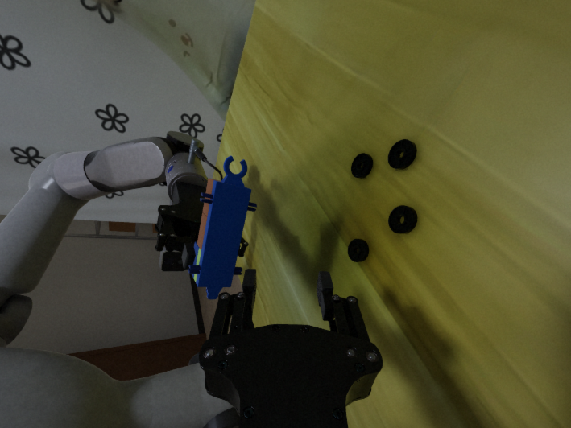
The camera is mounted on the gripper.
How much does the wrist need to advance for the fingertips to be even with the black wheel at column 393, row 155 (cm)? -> 11.5 centimetres
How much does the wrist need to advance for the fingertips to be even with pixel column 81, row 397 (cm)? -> 3.9 centimetres
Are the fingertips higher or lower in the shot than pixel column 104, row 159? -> lower
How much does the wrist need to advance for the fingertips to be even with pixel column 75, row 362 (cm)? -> 8.6 centimetres
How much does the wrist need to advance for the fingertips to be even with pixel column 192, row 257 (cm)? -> 4.8 centimetres
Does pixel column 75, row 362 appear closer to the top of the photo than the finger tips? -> no
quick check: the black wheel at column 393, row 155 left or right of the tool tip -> right
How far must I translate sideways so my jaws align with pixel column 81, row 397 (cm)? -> left by 28.8 centimetres
